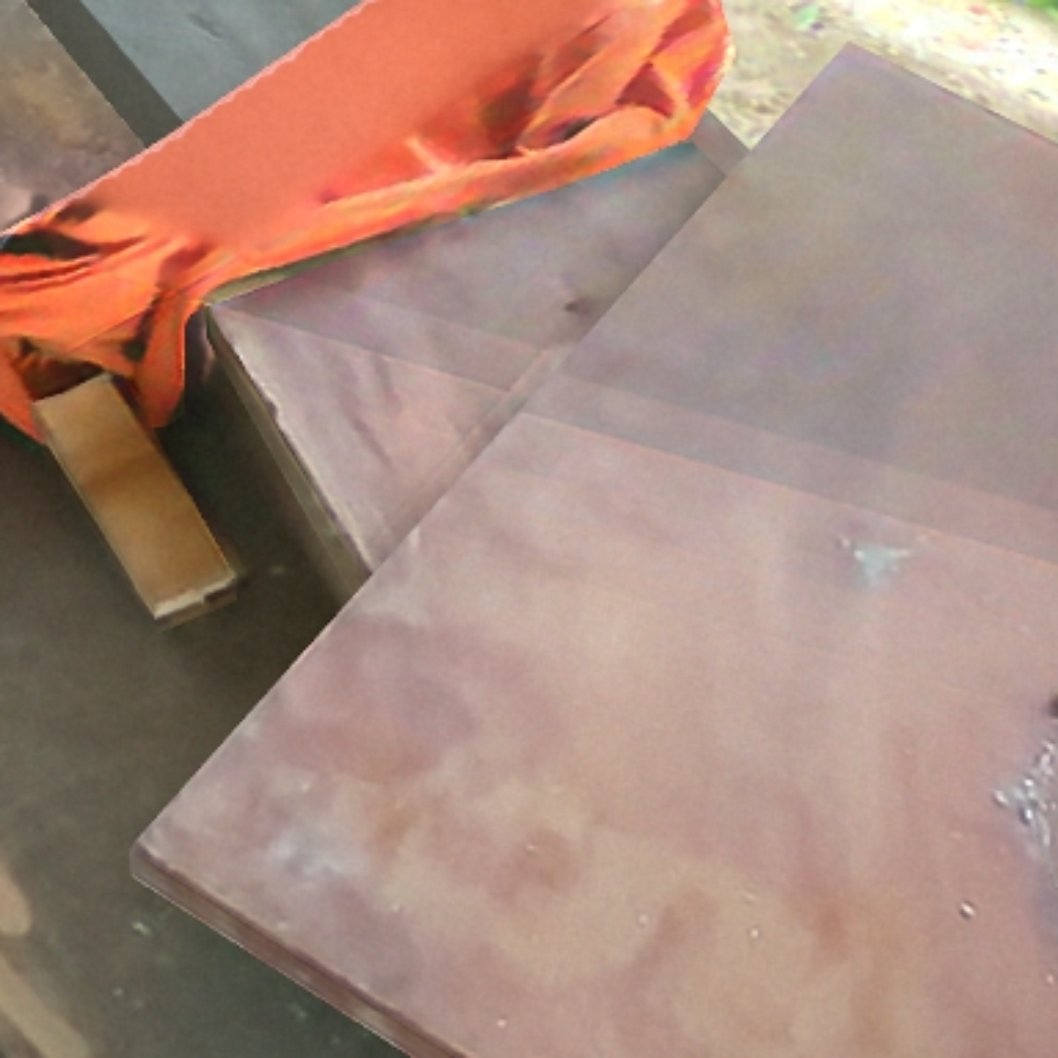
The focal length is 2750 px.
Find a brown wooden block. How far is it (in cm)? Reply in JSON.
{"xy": [108, 436], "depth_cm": 79.8}
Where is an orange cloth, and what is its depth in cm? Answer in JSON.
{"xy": [147, 232], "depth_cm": 81.5}
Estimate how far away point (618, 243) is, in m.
0.81
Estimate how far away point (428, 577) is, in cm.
72.0
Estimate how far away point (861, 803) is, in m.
0.68
